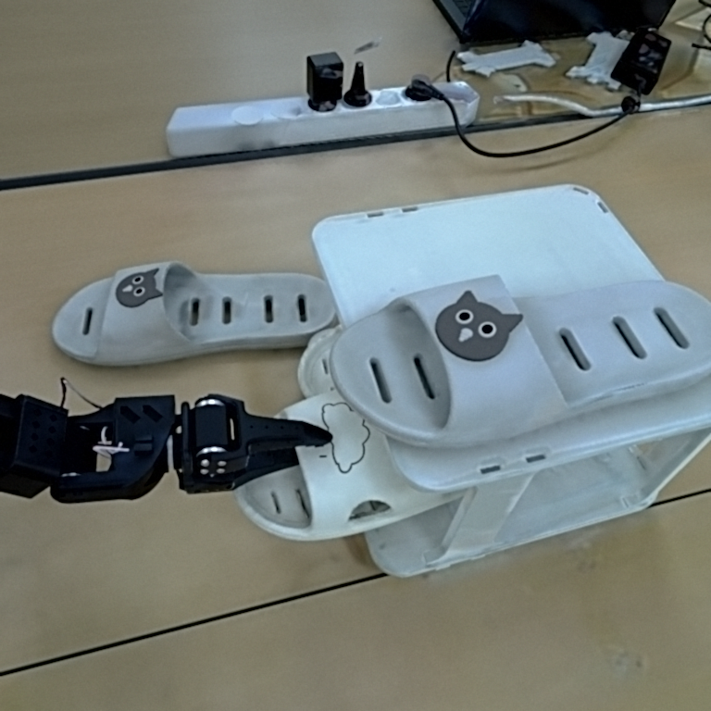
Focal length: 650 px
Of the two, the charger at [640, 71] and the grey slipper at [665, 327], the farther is the charger.
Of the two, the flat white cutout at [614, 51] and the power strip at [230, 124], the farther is the flat white cutout.
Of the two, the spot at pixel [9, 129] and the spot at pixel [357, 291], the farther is the spot at pixel [9, 129].
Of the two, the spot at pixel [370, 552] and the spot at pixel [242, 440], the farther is the spot at pixel [370, 552].
